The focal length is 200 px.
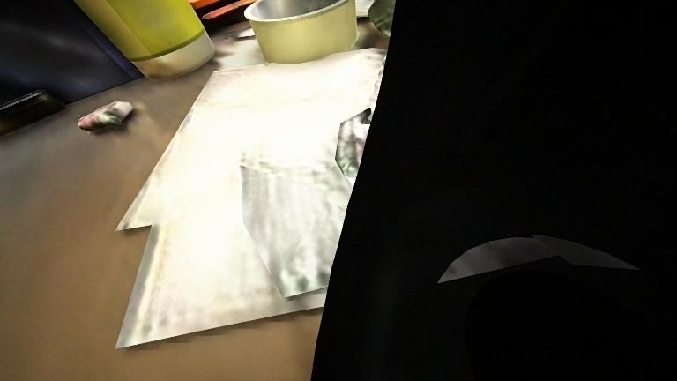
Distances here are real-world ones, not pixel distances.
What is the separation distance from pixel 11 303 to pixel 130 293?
52mm

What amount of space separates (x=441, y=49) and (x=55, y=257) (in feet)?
0.503

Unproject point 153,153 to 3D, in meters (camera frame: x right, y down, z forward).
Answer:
(-0.107, -0.021, 0.116)

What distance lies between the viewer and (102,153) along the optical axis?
0.411 feet

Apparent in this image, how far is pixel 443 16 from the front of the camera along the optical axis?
19mm

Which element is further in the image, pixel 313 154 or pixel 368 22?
pixel 368 22

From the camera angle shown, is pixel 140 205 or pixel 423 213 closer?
pixel 423 213

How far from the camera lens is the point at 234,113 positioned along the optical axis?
0.121 m

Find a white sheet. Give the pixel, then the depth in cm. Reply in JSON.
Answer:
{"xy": [278, 118], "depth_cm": 11.0}

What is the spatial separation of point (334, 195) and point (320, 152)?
0.025 metres

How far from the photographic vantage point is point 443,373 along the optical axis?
4.6 cm

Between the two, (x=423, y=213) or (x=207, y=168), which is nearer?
(x=423, y=213)

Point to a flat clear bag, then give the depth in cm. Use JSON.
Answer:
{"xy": [307, 231], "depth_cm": 6.8}

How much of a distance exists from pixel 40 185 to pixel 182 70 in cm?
11.9

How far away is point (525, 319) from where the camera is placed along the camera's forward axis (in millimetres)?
50

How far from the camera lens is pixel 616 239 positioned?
5.2 centimetres

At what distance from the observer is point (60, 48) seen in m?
0.153

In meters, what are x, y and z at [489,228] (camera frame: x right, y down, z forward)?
(0.045, 0.011, 0.059)

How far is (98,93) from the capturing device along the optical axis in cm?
18.1
